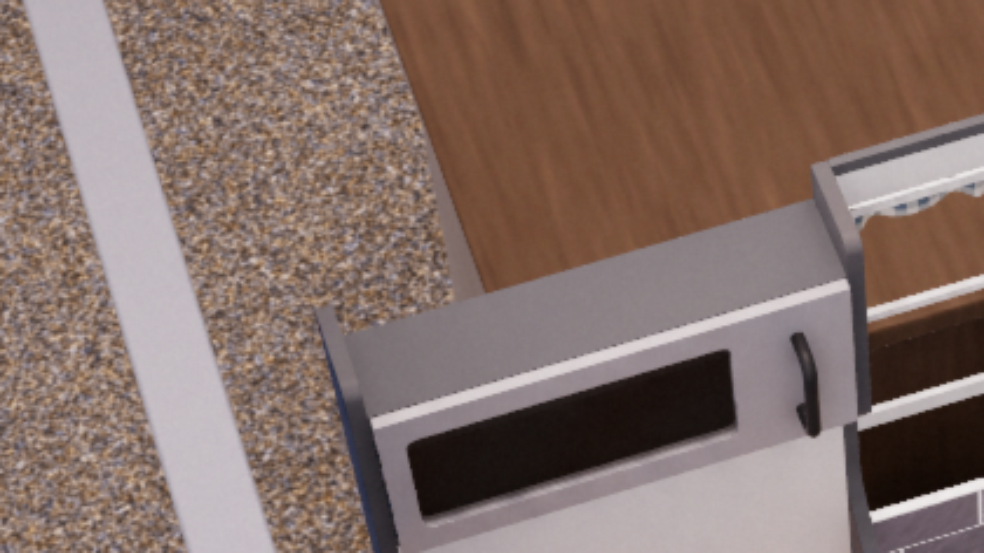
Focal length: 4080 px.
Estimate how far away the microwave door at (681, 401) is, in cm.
268.9
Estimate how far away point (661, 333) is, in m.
2.63
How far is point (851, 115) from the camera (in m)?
3.16
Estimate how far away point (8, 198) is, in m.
4.03
